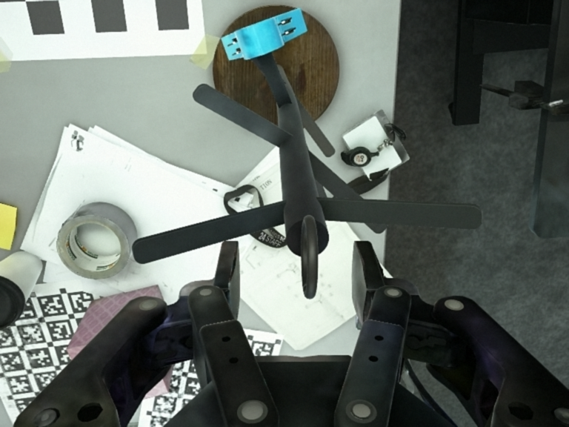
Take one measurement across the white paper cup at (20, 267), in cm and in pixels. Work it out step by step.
True size ≈ 5.9 cm
Edge pixels: (9, 255), (35, 284)
Size in the image = √((35 - 9)² + (284 - 255)²) = 39 px
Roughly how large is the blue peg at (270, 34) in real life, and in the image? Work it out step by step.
True size ≈ 7.8 cm
Edge pixels: (225, 51), (305, 22)
Size in the image = √((305 - 225)² + (51 - 22)²) = 85 px
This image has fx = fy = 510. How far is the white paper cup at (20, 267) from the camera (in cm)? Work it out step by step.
Distance from the camera = focal length × true size / size in the image = 510 × 5.9 / 39 = 77.2 cm
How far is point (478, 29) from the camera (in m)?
1.32
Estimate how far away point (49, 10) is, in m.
0.65
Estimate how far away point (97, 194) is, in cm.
74.4
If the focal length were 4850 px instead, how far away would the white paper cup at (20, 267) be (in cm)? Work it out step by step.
Distance from the camera = focal length × true size / size in the image = 4850 × 5.9 / 39 = 733.7 cm
